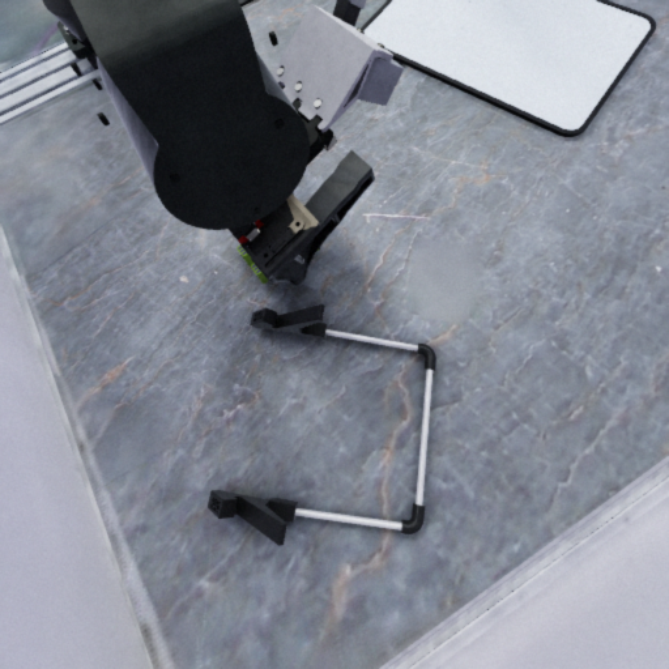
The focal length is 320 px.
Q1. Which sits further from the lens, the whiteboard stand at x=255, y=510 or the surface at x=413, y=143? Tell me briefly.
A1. The surface at x=413, y=143 is the farther one.

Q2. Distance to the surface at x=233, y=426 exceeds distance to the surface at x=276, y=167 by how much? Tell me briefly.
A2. Around 174 millimetres, I think.

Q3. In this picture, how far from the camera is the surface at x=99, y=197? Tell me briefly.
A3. It's about 377 millimetres away.

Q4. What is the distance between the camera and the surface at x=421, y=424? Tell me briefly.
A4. 285 millimetres or so.

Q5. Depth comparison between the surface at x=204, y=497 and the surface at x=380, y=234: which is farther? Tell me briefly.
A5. The surface at x=380, y=234 is more distant.

